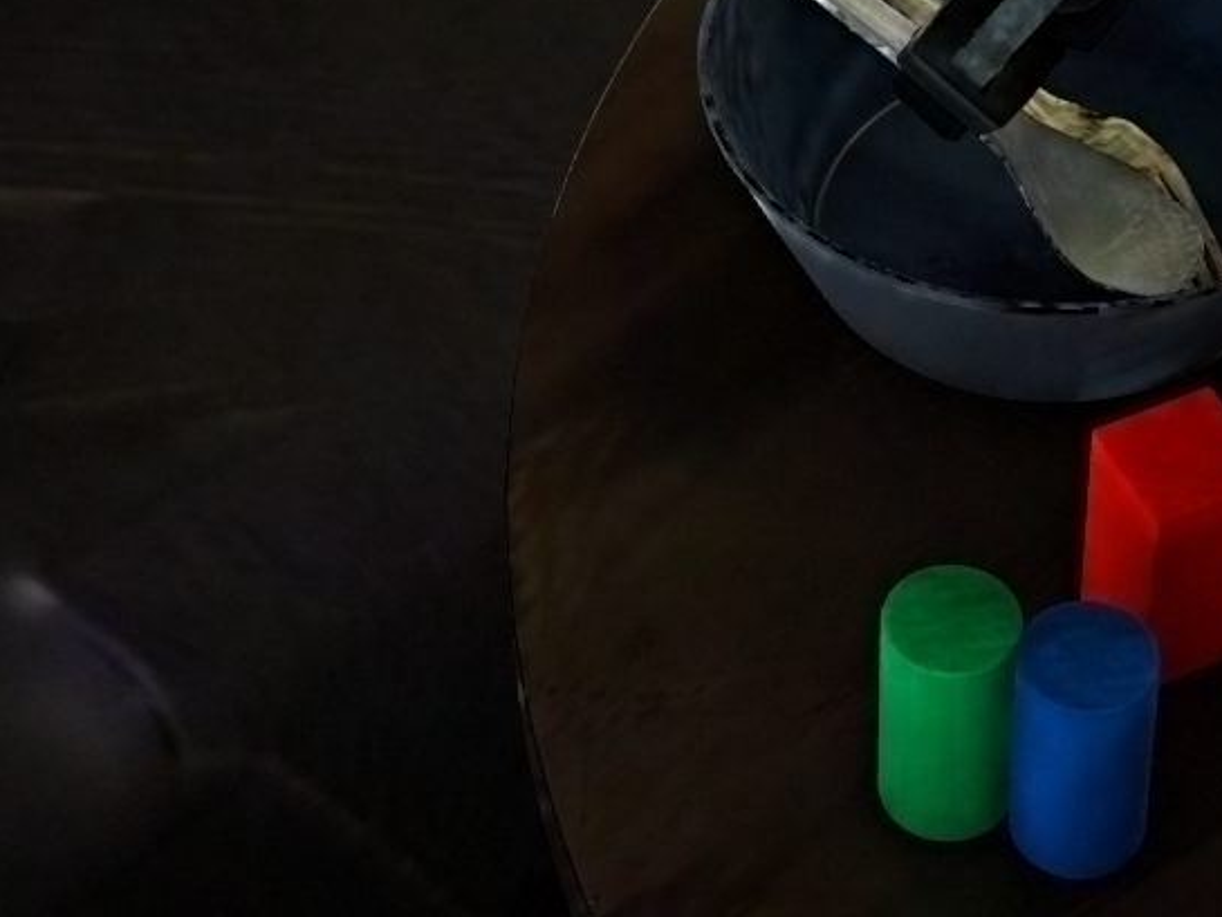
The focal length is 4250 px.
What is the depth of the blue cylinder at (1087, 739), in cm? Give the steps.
Actual size: about 2.9 cm
Edges: (1013, 736), (1151, 743)
Apparent size = sqrt((1151 - 1013)^2 + (743 - 736)^2) = 138 px
Distance from the camera = focal length * actual size / apparent size = 4250 * 2.9 / 138 = 89.3 cm
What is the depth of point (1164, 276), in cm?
101.0
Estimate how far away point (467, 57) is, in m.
2.08
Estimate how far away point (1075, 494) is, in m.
1.00
